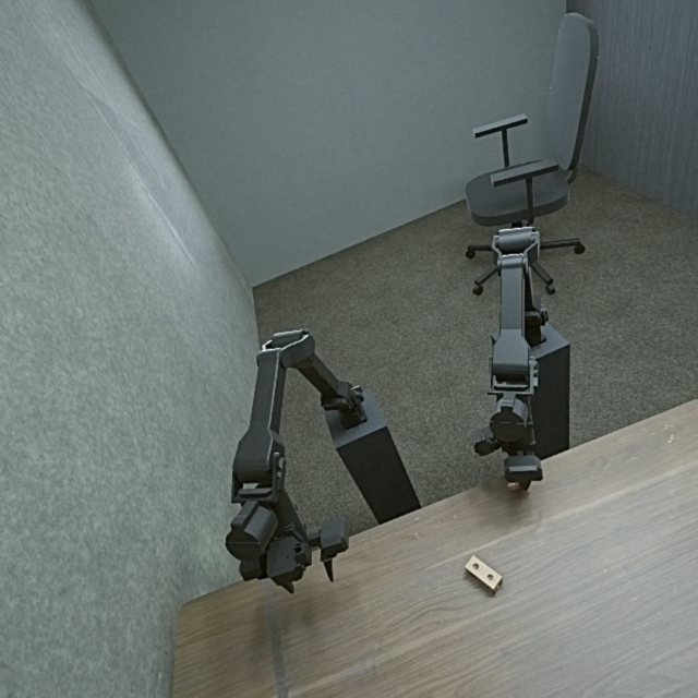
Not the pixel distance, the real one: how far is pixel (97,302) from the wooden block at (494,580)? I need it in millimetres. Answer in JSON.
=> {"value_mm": 1098}
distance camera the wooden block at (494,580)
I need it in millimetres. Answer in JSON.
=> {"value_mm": 794}
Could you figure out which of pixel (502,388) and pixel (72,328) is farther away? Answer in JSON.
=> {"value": "pixel (72,328)"}
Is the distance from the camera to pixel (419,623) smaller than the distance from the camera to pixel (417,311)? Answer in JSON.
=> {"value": true}
